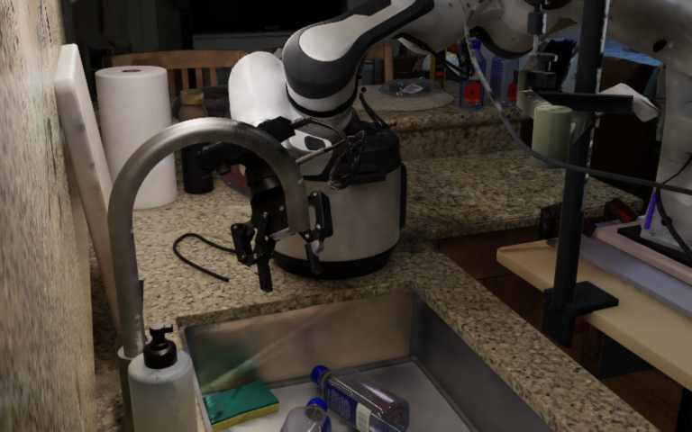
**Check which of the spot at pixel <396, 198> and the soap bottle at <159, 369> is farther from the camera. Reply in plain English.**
The spot at pixel <396, 198>, it's more distant.

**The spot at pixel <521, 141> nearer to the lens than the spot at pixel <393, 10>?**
Yes.

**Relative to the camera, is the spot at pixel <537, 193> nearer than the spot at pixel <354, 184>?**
No.

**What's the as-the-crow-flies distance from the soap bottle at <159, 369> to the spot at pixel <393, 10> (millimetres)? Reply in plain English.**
They're about 605 millimeters apart.

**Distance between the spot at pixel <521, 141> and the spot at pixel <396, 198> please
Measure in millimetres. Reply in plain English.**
approx 480 millimeters

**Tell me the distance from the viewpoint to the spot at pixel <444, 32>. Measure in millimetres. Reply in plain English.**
1086 millimeters, roughly.

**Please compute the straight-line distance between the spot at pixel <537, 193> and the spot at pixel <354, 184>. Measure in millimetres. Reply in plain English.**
Best guess: 669 millimeters.

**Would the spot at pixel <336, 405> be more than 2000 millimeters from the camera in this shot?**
No.

